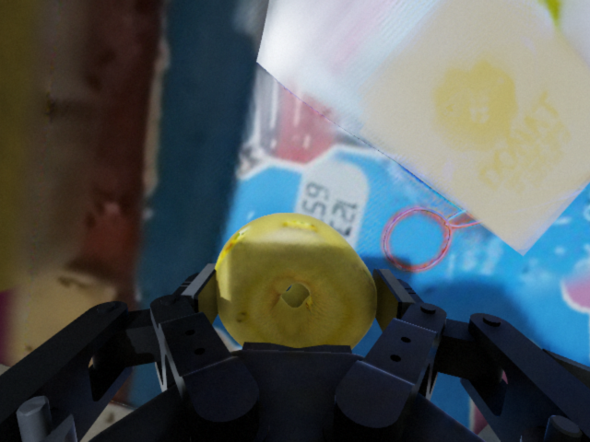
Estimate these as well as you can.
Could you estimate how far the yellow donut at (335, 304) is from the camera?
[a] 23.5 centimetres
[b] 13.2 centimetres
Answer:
[b]
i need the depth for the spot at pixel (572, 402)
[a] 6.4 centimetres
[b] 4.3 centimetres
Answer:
[a]
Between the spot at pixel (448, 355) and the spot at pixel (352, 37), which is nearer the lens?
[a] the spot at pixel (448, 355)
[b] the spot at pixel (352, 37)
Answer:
[a]
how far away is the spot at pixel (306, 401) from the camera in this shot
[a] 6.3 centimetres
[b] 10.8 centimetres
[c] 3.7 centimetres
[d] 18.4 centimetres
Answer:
[a]
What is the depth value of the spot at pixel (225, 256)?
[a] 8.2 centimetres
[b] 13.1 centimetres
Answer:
[b]
